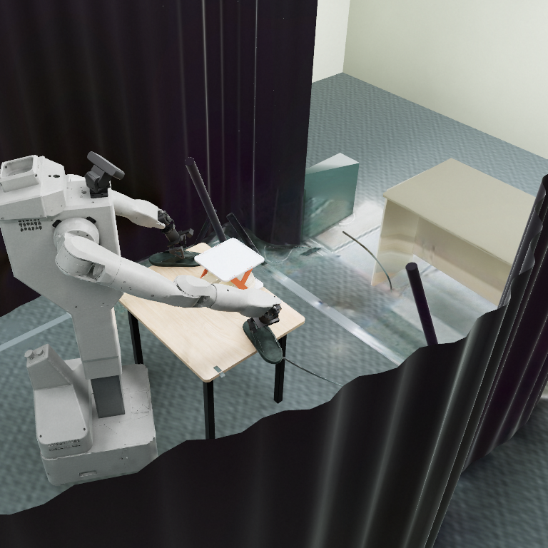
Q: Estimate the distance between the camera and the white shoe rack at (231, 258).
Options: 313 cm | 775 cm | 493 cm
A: 313 cm
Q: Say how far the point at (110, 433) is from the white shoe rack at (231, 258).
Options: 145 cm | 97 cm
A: 97 cm
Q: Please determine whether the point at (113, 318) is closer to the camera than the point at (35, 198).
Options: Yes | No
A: No
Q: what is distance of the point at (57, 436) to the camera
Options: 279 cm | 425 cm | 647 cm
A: 279 cm
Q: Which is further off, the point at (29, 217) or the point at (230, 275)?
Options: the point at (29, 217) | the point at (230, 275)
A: the point at (230, 275)
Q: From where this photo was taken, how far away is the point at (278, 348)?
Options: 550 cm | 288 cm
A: 288 cm
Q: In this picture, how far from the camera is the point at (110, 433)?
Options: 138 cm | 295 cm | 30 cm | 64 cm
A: 295 cm
